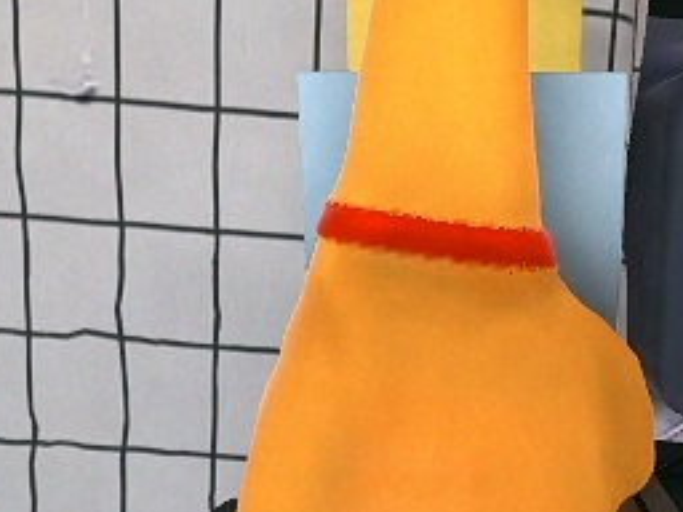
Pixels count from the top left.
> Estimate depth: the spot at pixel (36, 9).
318 millimetres, roughly.
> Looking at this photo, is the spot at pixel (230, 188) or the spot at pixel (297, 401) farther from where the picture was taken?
The spot at pixel (230, 188) is the more distant one.
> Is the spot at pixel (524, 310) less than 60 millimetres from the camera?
No
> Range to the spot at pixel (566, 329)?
The camera is 121 millimetres from the spot at pixel (566, 329).
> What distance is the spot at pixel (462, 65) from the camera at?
About 121 millimetres from the camera.
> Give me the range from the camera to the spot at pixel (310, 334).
The camera is 121 millimetres from the spot at pixel (310, 334).
